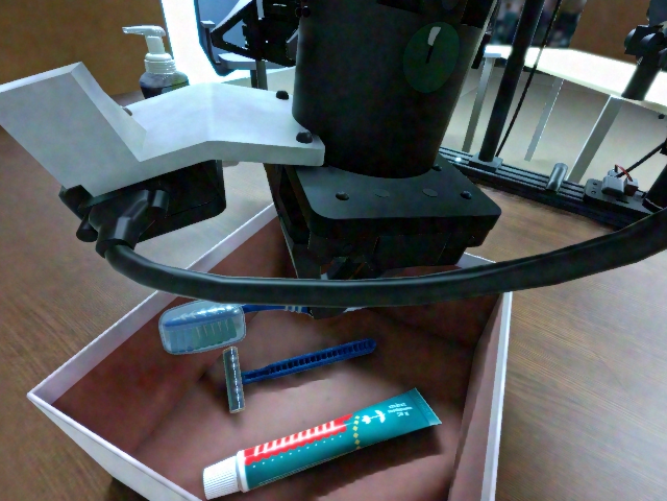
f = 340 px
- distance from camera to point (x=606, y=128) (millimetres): 1248
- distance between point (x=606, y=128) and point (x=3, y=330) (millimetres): 1725
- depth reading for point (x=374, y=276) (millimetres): 164
